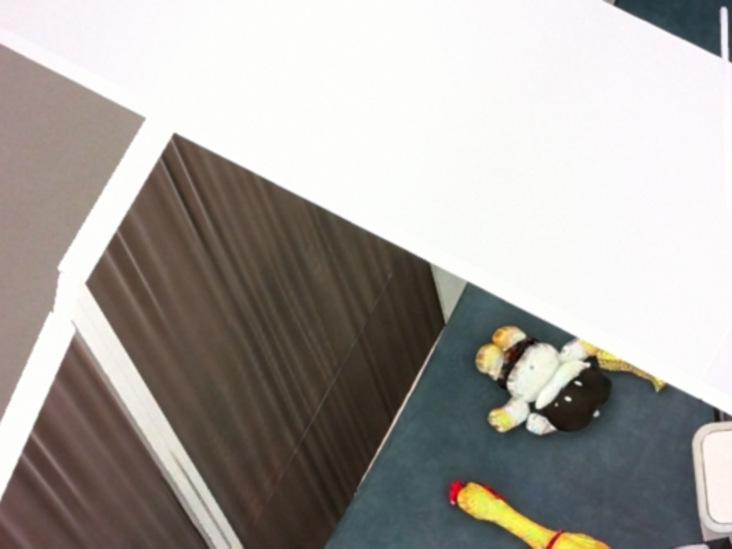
how far away is the yellow rubber chicken seen at 504,516 from the spot at 241,512
(Unit: feet)
Answer: Best guess: 1.2ft.
Can you measure the spot at 61,345 to the spot at 187,424 in feet?
Answer: Best guess: 2.2ft.
Less than 30ft from the camera: is that where the yellow rubber chicken seen at 504,516 is?
Answer: yep
What's the distance from my viewpoint to the spot at 187,424 in feet?
Answer: Maybe 13.5ft.
Give an estimate of the distance between the spot at 584,452 and the spot at 98,210. (Unit: feet)
Answer: ~3.7ft
distance from camera to the spot at 241,512 in feet?
Answer: About 14.9ft from the camera.
